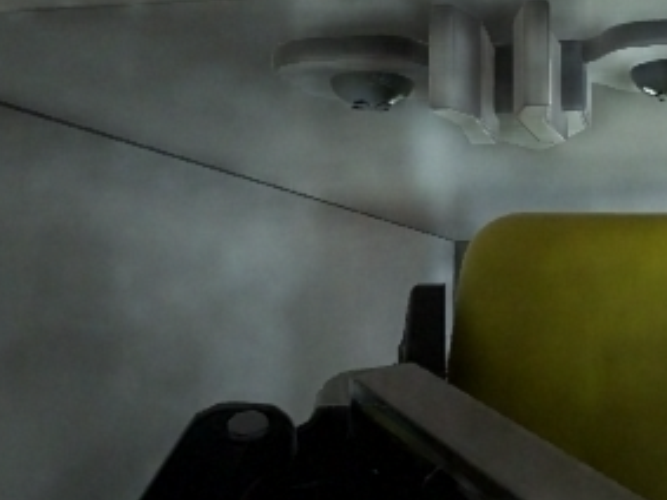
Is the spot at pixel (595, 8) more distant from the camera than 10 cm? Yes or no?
no
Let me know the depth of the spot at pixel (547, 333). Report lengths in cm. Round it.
13 cm
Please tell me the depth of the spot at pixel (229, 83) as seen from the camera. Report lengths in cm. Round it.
9 cm
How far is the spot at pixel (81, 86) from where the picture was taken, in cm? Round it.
9 cm
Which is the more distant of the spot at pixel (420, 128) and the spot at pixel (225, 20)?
the spot at pixel (420, 128)
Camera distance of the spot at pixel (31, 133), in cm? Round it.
11 cm
